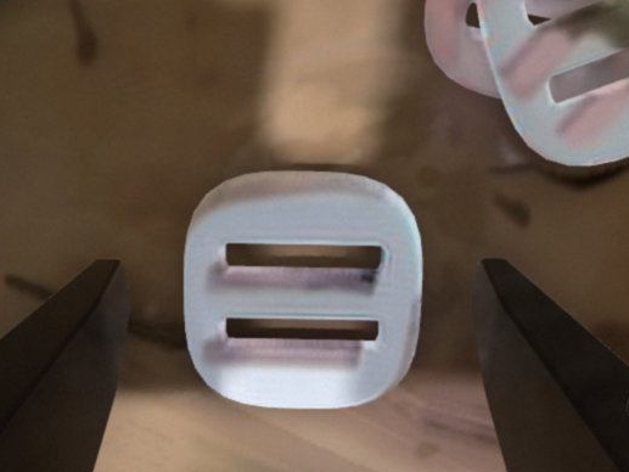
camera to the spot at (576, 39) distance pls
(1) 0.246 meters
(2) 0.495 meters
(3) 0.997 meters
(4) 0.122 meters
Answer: 4
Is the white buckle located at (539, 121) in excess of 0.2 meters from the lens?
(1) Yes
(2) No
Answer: 2
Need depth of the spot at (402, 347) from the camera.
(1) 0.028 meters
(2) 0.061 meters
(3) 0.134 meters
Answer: 3
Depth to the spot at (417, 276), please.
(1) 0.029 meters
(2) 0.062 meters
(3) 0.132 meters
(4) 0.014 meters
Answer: 3
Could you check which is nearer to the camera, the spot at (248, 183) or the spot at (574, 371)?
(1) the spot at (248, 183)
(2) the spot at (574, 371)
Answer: 2
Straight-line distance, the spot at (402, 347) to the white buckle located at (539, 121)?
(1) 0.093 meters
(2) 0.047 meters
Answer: 2
